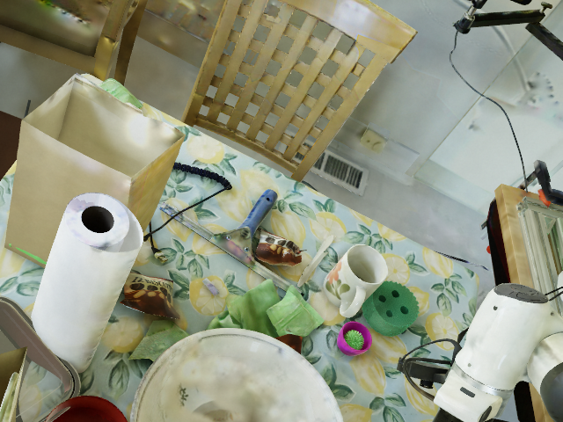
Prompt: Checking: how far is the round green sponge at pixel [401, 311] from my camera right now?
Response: 144 cm

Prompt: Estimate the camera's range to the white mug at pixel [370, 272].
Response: 143 cm

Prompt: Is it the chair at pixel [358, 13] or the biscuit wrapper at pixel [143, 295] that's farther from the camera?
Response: The chair

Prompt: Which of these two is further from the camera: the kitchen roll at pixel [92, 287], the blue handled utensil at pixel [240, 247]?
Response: The blue handled utensil

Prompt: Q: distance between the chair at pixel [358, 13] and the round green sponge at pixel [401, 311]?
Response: 67 cm

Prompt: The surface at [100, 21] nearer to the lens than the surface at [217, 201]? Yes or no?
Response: No

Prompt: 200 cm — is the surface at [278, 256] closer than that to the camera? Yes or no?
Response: Yes

